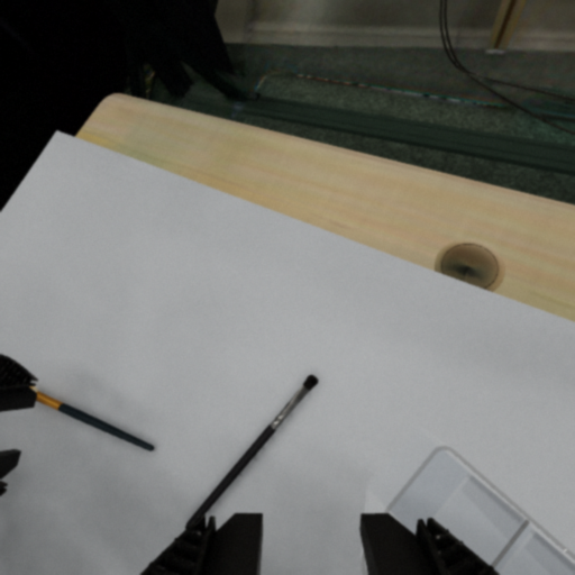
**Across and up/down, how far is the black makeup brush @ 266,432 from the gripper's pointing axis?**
You'd move 2.4 centimeters left and 6.8 centimeters down.

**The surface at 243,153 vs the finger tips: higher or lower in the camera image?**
The surface at 243,153 is higher in the camera image.

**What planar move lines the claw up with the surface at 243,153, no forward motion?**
Correction is 6.0 centimeters left and 16.0 centimeters up.

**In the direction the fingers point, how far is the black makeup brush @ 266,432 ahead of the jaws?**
I'd say 11.8 centimeters.

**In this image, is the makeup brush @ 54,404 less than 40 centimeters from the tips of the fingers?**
Yep

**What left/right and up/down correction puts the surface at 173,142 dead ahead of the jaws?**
Correction is 15.6 centimeters left and 18.0 centimeters up.

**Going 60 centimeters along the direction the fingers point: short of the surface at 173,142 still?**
Nope

